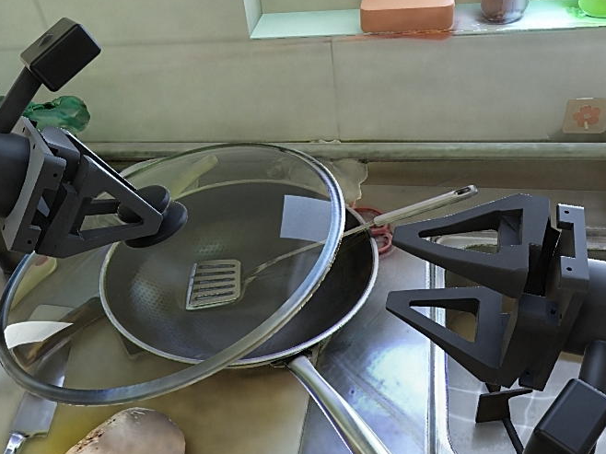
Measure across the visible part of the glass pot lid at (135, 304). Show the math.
Physical size ~ 27.4 cm
Edges: (28, 391), (316, 160)
Size in the image = sqrt((316 - 28)**2 + (391 - 160)**2) = 369 px
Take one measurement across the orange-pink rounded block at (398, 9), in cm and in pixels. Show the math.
Physical size ~ 11.7 cm
Edges: (360, 11), (453, 7)
Size in the image = sqrt((453 - 360)**2 + (11 - 7)**2) = 93 px
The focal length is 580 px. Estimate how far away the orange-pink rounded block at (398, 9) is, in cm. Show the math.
Distance from the camera = focal length * physical size / size in the image = 580 * 11.7 / 93 = 73.0 cm
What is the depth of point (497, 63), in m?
0.78
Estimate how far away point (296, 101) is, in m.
0.88
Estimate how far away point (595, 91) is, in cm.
77.1
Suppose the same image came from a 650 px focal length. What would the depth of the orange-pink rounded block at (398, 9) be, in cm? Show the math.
Distance from the camera = focal length * physical size / size in the image = 650 * 11.7 / 93 = 81.8 cm
